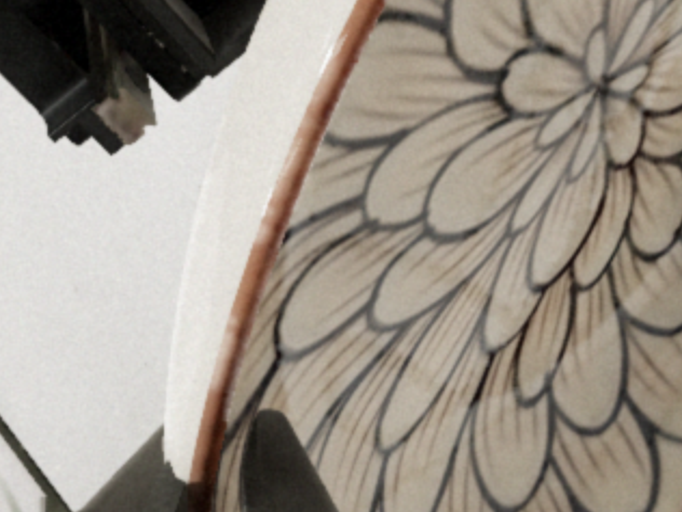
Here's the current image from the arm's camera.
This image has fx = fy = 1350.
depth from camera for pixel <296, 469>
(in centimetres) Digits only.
11.9
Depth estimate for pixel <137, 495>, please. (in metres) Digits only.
0.111
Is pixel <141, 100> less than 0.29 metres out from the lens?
yes
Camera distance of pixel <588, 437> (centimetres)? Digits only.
24.5
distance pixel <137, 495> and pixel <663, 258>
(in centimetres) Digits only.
15.5
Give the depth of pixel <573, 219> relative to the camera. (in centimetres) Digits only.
21.0
